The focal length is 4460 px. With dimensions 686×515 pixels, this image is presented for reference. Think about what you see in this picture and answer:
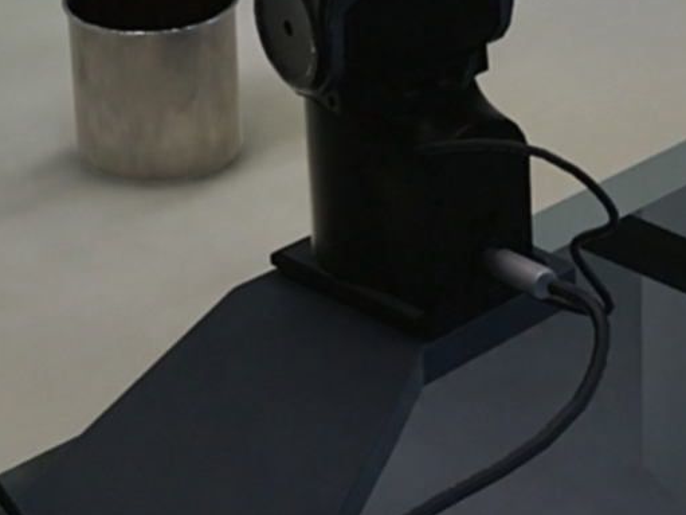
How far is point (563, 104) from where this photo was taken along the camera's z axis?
2.150 meters

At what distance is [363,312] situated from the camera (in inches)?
74.29

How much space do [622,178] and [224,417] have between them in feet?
1.119

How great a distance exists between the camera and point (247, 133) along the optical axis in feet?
6.999

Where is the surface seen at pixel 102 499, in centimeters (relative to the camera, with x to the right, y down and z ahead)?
(-9.5, 9.5, 176.3)

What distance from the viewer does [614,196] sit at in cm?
208.8

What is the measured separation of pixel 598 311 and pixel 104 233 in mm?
309

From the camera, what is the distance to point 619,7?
2.247m

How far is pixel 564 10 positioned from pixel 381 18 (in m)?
0.432

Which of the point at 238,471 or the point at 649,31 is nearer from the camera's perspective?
the point at 238,471

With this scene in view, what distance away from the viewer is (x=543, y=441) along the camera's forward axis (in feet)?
5.887

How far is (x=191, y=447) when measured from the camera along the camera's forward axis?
1.796m

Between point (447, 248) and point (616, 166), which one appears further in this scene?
point (616, 166)

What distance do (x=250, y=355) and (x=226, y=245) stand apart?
17.8cm

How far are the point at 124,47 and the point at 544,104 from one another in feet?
0.723

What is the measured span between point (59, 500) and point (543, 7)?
575 millimetres

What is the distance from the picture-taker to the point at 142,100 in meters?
2.068

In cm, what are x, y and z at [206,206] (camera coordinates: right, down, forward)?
(-6.3, -2.4, 206.7)

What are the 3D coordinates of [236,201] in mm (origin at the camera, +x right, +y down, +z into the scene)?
(-49, -26, 2071)

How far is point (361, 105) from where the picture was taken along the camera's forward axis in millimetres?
1845
